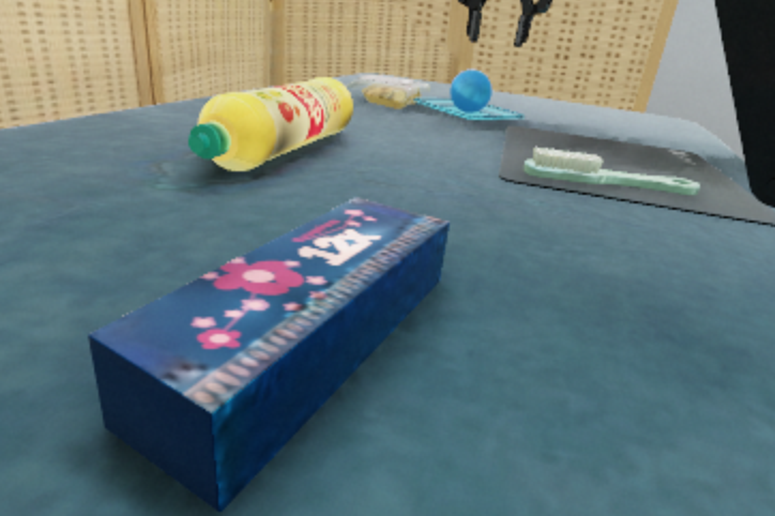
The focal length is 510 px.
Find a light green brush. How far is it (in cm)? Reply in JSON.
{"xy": [534, 165], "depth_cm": 48.0}
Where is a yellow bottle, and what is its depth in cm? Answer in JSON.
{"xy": [285, 123], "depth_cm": 41.6}
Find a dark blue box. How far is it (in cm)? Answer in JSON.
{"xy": [345, 281], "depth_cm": 18.8}
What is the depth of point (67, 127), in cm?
47.4
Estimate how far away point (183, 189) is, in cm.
35.9
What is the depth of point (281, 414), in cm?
15.2
